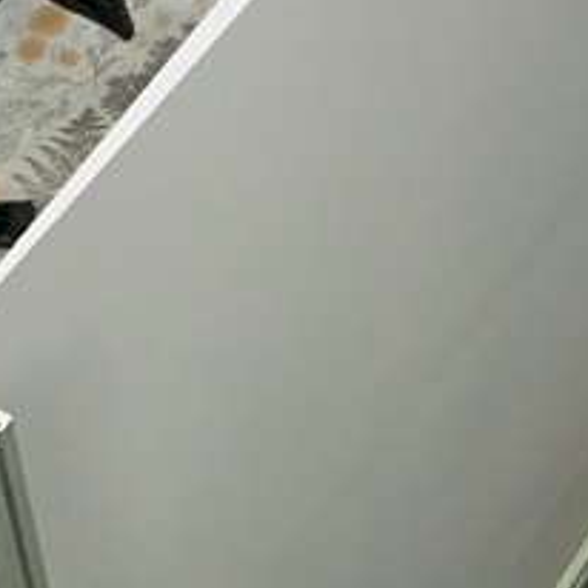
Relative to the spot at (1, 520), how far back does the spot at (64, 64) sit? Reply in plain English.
With the spot at (1, 520) set to zero depth, the spot at (64, 64) sits at 1.38 metres.

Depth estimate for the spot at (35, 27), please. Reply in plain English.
The z-distance from the camera to the spot at (35, 27) is 3.42 metres.

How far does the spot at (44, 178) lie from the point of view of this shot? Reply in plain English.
The camera sees the spot at (44, 178) at a depth of 3.30 metres.

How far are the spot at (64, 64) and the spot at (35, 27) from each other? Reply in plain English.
distance from the spot at (64, 64) to the spot at (35, 27) is roughly 0.06 metres

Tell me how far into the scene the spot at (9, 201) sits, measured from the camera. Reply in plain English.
The spot at (9, 201) sits 3.27 metres from the camera.

